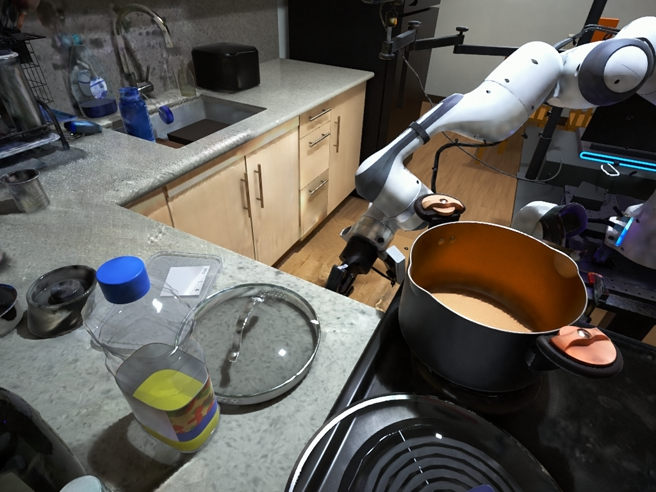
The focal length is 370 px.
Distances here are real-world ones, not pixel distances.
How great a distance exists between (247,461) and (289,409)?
0.278 feet

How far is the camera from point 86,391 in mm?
540

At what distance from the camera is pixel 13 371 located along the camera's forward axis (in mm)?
561

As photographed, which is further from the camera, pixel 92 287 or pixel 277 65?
pixel 277 65

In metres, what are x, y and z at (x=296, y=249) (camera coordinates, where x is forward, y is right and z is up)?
(2.229, -0.189, -0.021)

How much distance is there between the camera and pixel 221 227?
144.2cm

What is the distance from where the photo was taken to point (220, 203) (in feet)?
4.557

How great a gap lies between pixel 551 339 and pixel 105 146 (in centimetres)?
133.6

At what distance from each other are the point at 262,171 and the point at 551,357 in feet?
4.450

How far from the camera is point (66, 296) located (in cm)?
61.7

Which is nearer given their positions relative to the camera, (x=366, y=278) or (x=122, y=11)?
(x=122, y=11)

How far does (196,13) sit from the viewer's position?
1752 mm

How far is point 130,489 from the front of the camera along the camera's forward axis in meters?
0.442

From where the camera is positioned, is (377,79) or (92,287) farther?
(377,79)

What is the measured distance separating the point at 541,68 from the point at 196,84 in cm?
158.4

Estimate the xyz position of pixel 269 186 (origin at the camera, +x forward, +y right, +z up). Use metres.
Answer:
(1.651, -0.258, 0.261)

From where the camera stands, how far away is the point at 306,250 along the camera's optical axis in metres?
2.223

